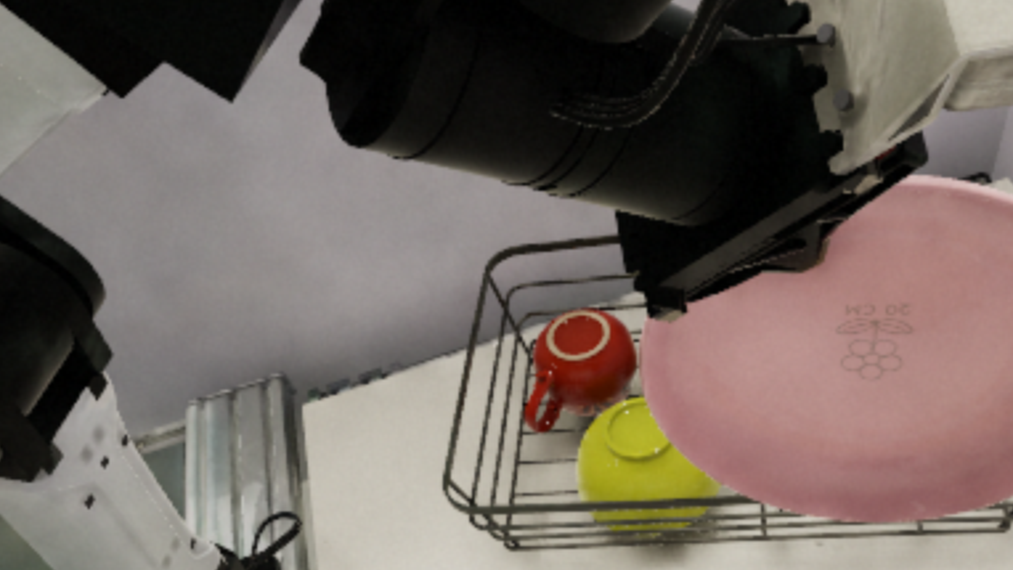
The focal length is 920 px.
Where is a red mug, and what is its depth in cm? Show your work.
Location: (582, 343)
Opposite edges: (580, 310), (580, 415)
Apparent size = 415 - 310 = 105 px
True size ≈ 8.4 cm
Distance = focal length * true size / apparent size = 920 * 8.4 / 105 = 73.6 cm
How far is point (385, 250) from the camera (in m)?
0.791
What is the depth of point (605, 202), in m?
0.250
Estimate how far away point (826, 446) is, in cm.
45.4
